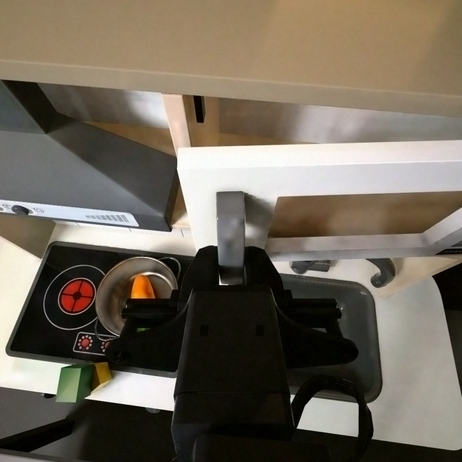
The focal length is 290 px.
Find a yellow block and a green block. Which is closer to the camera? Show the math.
Yellow block: pixel (103, 376), depth: about 40.6 cm
Green block: pixel (70, 381), depth: about 35.7 cm
Compare the depths: 35.7 < 40.6
Closer: green block
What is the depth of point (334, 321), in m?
0.13
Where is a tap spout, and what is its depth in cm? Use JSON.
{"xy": [380, 276], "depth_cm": 40.3}
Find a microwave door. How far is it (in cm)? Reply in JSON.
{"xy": [247, 201], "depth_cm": 14.2}
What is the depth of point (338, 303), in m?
0.53
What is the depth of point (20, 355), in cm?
43.8
